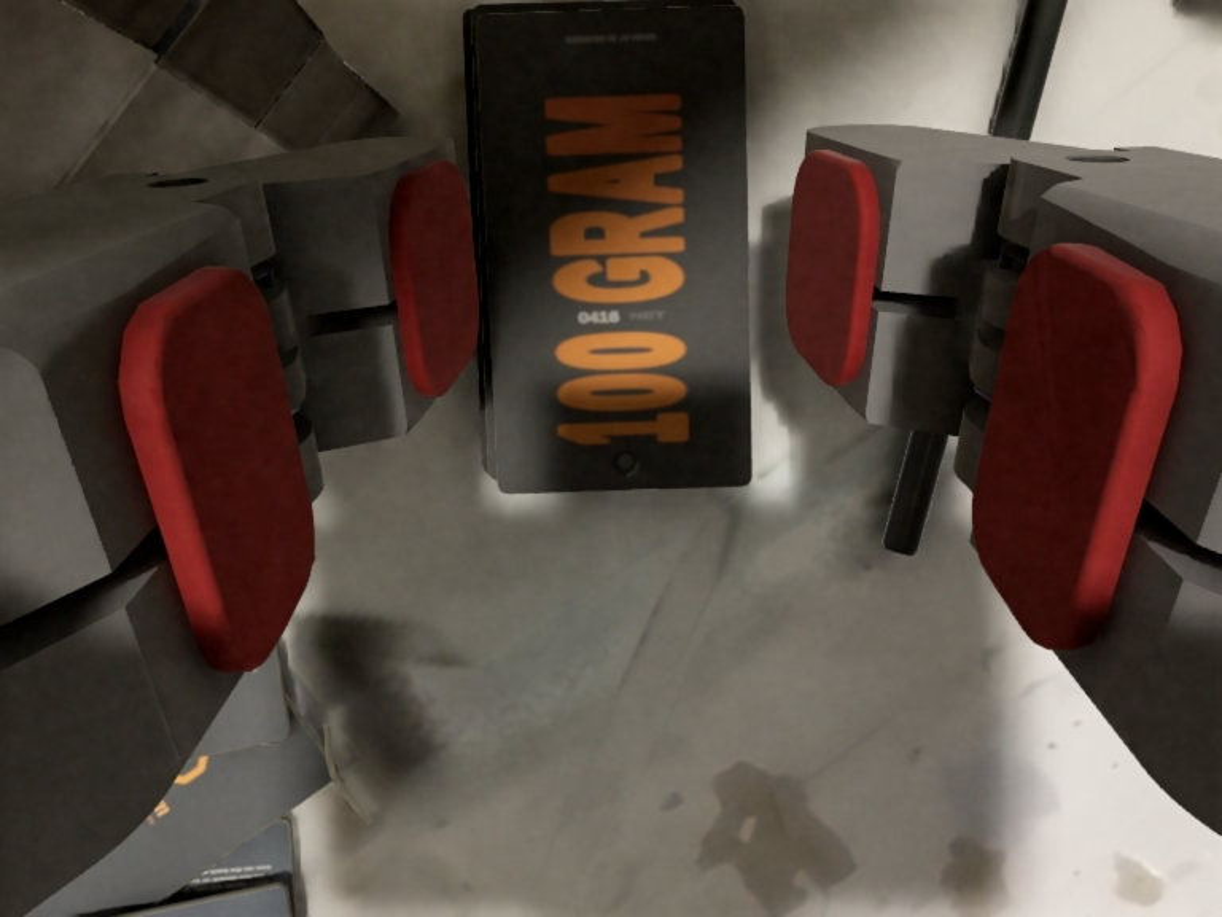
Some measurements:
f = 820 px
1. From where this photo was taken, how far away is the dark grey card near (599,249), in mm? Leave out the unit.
156
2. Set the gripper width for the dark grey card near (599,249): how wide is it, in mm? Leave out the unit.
50
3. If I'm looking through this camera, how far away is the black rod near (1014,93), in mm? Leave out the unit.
171
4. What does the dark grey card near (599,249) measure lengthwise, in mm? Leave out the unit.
90
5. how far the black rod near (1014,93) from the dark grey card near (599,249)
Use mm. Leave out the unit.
95
